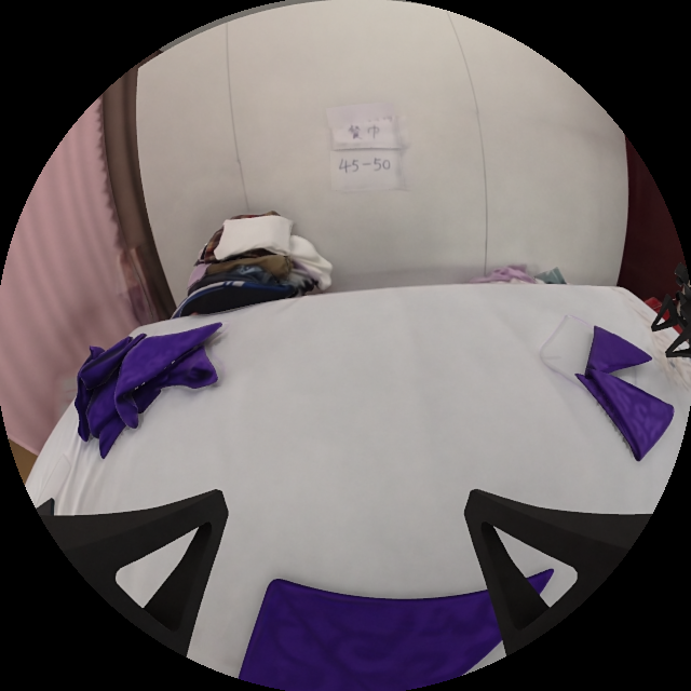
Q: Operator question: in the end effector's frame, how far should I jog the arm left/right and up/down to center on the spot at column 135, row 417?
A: 0.34 meters left, 0.07 meters down
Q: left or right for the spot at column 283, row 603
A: left
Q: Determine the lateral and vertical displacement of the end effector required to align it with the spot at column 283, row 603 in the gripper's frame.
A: 0.05 meters left, 0.14 meters down
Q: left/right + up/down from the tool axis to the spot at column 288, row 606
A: 0.04 meters left, 0.14 meters down
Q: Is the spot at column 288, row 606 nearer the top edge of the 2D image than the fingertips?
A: no
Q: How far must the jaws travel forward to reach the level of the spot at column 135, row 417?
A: 0.19 meters
